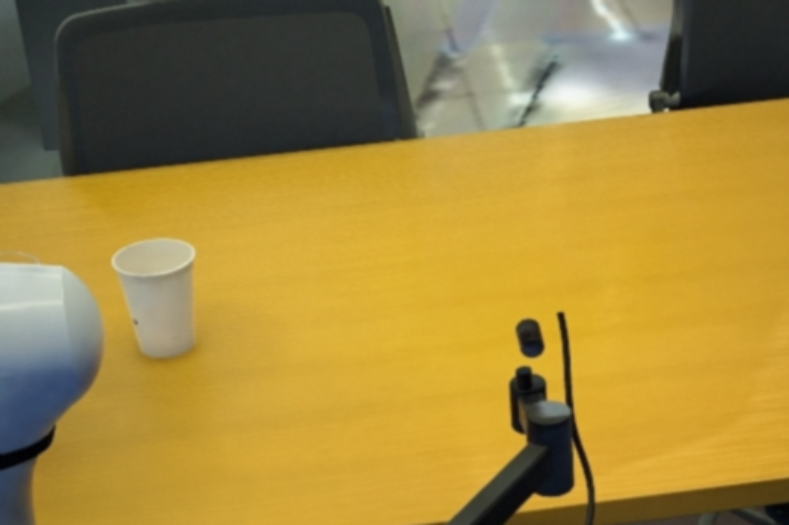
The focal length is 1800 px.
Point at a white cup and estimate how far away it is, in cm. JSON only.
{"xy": [159, 284], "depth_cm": 189.8}
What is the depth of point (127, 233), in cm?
224.1
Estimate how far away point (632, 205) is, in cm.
221.9
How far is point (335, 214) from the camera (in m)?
2.25
